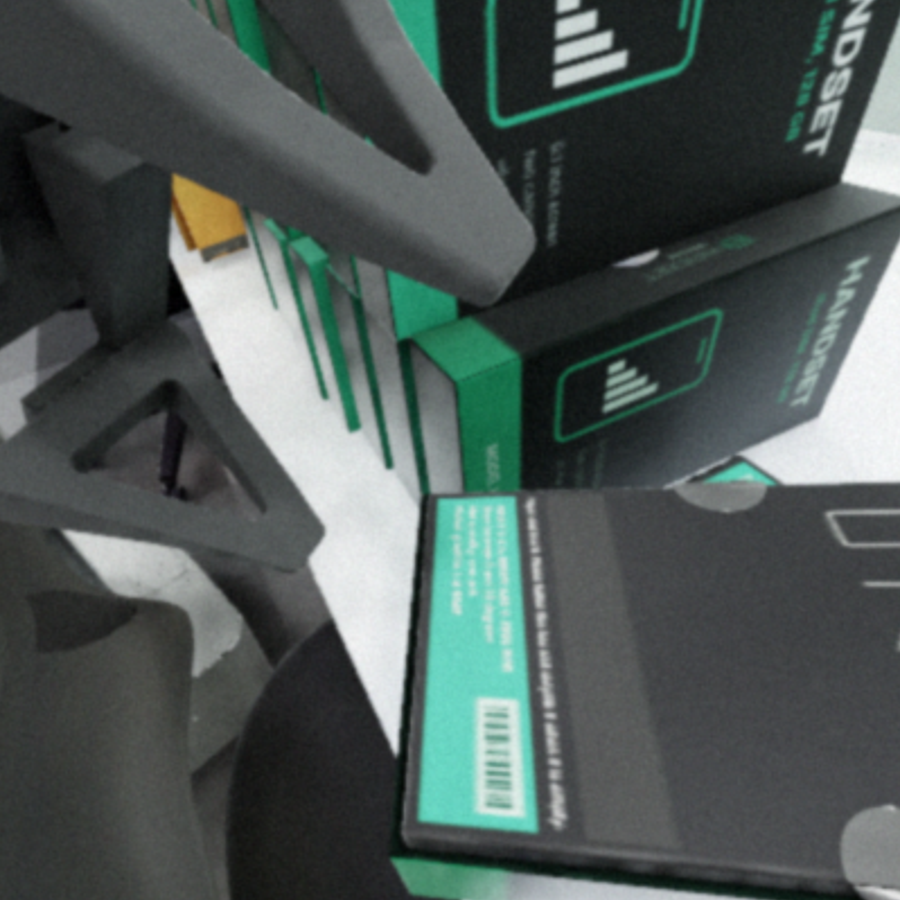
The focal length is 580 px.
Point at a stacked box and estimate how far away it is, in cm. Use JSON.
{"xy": [774, 280], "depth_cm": 21.8}
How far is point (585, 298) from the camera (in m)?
0.213
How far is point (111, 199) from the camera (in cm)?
11.7
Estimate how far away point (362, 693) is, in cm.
49.0
